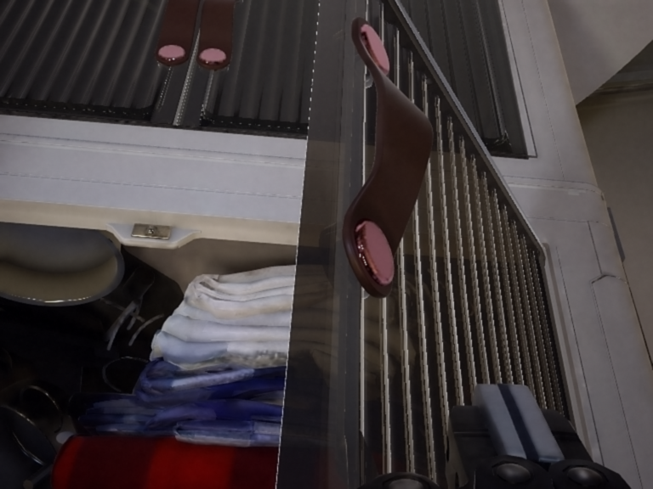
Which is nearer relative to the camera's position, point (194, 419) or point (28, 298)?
point (194, 419)

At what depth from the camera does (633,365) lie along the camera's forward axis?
31.9 centimetres

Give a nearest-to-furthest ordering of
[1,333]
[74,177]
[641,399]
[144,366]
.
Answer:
[641,399] → [74,177] → [1,333] → [144,366]

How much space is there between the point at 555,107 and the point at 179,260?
24.2 cm

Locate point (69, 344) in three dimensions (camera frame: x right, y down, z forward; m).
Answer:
(-0.177, 0.069, 0.505)

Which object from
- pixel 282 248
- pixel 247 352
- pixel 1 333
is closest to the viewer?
pixel 247 352

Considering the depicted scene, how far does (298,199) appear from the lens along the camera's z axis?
1.209 ft

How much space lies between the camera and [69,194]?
35.8 centimetres

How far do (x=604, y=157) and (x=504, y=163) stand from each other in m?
0.45

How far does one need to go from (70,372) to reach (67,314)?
0.09 m

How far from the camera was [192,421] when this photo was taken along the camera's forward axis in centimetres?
37.5

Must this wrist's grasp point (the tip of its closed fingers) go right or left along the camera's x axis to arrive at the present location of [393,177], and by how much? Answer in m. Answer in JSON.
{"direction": "left", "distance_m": 0.022}

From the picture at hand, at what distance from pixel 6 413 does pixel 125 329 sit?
11.5 centimetres

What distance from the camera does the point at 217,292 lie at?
0.41m

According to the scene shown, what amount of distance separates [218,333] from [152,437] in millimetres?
64

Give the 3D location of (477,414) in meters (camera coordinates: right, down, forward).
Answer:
(0.031, 0.035, 0.151)

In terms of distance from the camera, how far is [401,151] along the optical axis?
0.17 meters

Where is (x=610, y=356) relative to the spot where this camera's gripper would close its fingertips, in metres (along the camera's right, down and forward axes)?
(0.087, 0.008, 0.157)

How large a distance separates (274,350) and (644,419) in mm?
184

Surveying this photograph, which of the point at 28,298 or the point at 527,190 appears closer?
the point at 527,190

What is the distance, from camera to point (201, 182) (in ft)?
1.22

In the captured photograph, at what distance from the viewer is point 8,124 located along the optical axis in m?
0.39

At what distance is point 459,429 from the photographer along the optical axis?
0.15 metres

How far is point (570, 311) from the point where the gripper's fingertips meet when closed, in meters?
0.19

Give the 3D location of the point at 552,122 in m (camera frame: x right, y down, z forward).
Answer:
(0.131, -0.071, 0.425)

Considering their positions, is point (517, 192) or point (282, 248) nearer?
point (517, 192)

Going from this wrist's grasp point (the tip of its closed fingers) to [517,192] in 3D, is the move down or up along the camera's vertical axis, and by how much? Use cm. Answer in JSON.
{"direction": "up", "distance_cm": 6.9}
